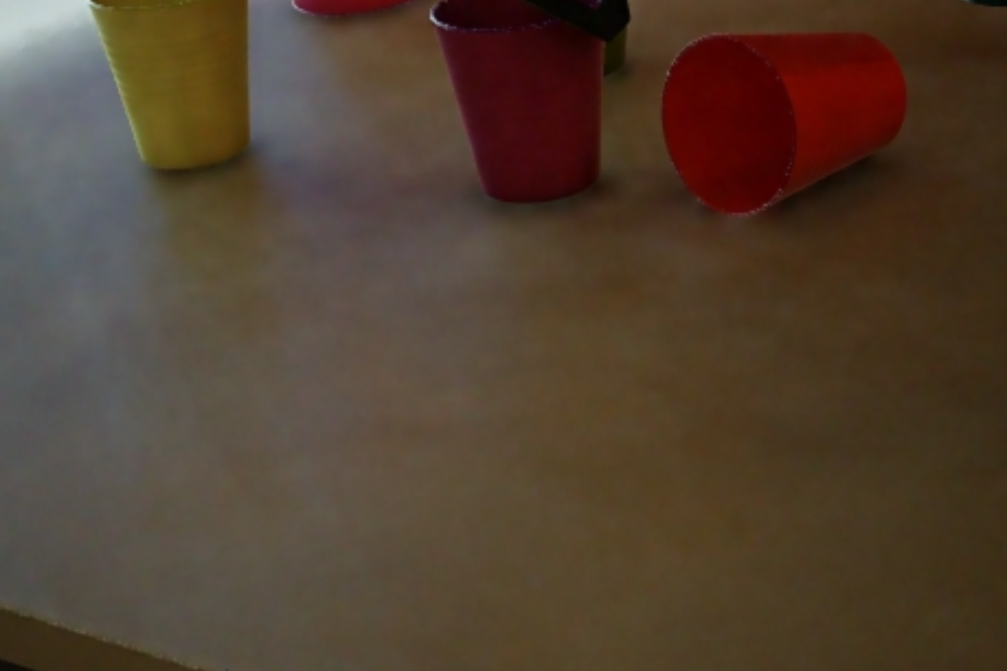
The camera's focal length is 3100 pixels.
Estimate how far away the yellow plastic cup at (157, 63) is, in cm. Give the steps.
True span ≈ 6.4 cm
Opposite edges: (109, 65), (247, 62)
Span in pixels = sqrt((247 - 109)^2 + (65 - 62)^2) = 138 px
Distance = focal length * true span / span in pixels = 3100 * 6.4 / 138 = 143.8 cm
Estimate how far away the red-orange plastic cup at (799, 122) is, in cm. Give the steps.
True span ≈ 10.1 cm
Opposite edges: (662, 128), (903, 119)
Span in pixels = sqrt((903 - 662)^2 + (128 - 119)^2) = 241 px
Distance = focal length * true span / span in pixels = 3100 * 10.1 / 241 = 129.9 cm
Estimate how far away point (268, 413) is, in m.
1.18
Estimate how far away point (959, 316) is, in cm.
116.1
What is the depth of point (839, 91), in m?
1.27
